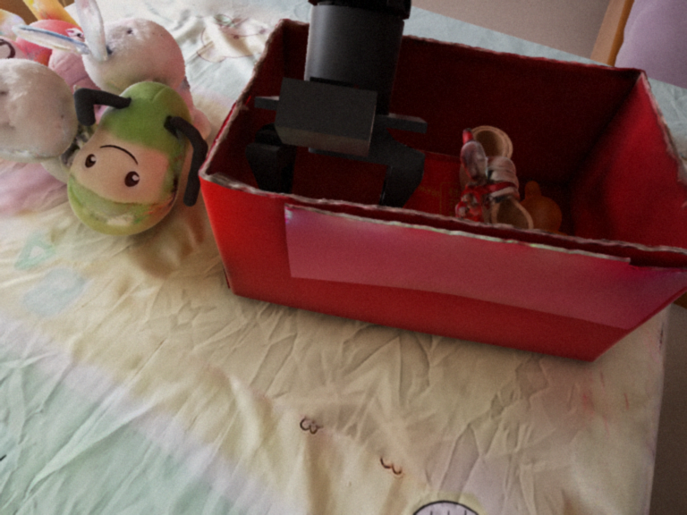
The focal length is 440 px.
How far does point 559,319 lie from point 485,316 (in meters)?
0.046

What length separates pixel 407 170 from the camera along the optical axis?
26.2cm

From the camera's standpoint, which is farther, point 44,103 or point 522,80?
point 522,80

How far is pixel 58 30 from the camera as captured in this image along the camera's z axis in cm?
41.0

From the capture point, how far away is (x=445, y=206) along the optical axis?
1.100ft

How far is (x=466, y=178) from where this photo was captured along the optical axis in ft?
1.100

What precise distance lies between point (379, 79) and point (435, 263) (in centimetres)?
11.3

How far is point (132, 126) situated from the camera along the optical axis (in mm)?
312

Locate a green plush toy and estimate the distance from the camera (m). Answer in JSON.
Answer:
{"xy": [150, 160], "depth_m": 0.318}

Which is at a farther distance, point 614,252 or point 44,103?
point 44,103

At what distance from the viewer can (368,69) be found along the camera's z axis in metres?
0.251

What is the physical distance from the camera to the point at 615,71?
32.3 cm

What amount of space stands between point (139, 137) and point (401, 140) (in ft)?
0.730

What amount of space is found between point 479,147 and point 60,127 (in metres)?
0.294

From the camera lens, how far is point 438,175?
35.5 centimetres

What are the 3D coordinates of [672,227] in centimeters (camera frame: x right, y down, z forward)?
(19.5, -1.8, 25.9)

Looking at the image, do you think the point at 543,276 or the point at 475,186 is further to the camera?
the point at 475,186

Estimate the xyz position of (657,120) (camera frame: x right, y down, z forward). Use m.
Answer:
(0.209, -0.091, 0.290)
